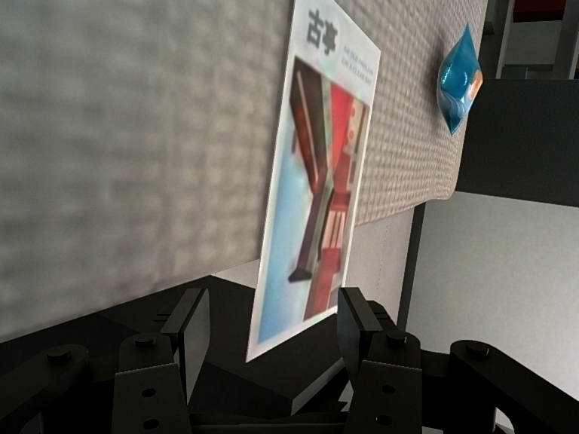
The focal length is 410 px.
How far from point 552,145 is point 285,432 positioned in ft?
5.072

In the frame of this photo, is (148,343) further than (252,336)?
No

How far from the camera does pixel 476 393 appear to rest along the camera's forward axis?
96 millimetres

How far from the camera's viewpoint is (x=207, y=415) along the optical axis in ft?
0.262

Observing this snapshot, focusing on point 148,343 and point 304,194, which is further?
point 304,194

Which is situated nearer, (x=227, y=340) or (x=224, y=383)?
(x=224, y=383)

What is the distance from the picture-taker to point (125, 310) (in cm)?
29.6

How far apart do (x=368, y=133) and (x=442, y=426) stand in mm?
158

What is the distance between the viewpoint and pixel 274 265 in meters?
0.160

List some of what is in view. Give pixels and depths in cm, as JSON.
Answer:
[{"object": "postcard", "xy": [314, 216], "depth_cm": 18.4}, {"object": "blue packet", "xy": [451, 80], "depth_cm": 31.2}]

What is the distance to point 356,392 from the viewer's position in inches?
2.99

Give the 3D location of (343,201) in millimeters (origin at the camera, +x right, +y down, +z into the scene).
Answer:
(28, -8, 211)

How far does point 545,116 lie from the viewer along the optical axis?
4.389 feet

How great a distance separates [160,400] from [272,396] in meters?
0.156

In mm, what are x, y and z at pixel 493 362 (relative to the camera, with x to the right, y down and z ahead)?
(47, 34, 96)

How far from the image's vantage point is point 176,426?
6.7cm

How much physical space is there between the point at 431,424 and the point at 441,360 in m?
0.015

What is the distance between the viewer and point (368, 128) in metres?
0.224
